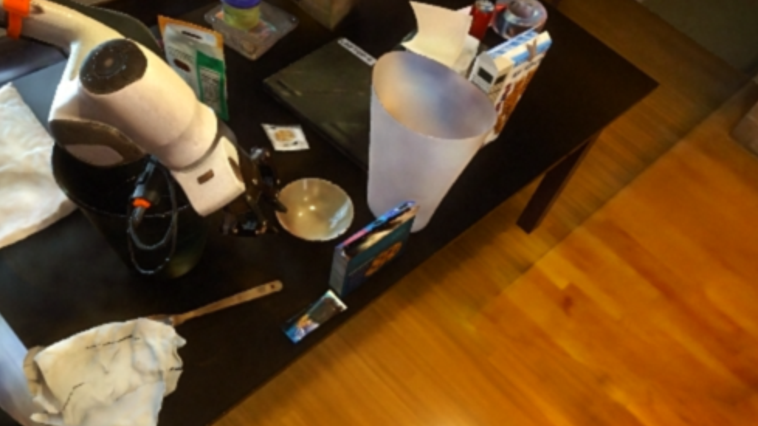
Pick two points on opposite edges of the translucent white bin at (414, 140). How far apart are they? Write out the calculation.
True size ≈ 30.5 cm
Edge pixels: (367, 191), (452, 69)
Size in pixels = √((452 − 367)² + (191 − 69)²) = 149 px
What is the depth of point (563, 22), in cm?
186.5
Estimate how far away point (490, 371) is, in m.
2.09
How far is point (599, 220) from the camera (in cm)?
251.1
